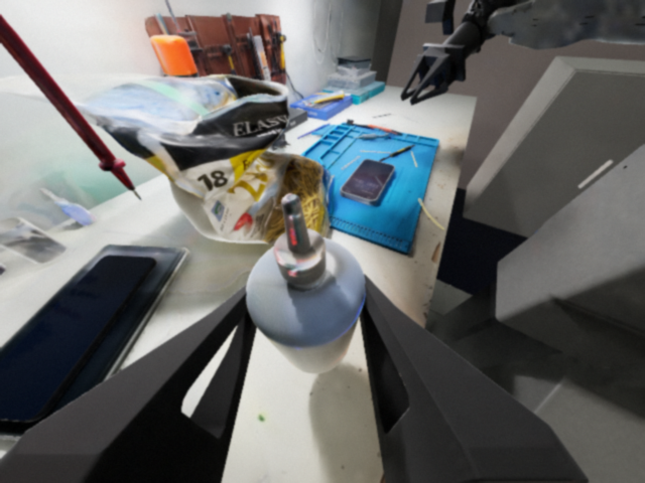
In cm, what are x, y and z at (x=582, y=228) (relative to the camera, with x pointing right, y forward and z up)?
(38.4, 28.0, 1.9)

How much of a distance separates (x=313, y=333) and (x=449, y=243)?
1488 millimetres

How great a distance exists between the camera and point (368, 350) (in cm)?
8.7

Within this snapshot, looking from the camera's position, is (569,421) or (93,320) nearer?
(93,320)

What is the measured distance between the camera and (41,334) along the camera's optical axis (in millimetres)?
196

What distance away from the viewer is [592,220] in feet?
0.887

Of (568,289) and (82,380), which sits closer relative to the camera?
(82,380)

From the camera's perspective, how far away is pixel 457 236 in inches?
51.85

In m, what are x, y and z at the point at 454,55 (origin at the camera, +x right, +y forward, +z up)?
(0.262, 0.377, 0.370)

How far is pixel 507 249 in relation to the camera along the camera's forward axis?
1.250 meters

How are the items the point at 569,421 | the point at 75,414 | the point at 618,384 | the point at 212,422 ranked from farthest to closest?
the point at 569,421
the point at 618,384
the point at 212,422
the point at 75,414

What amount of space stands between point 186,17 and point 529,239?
795mm

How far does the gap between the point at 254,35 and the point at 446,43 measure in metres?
0.450

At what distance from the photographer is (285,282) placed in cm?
8.3

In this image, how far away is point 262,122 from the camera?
0.771 ft

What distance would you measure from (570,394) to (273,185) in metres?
0.753

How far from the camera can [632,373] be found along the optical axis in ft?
1.161
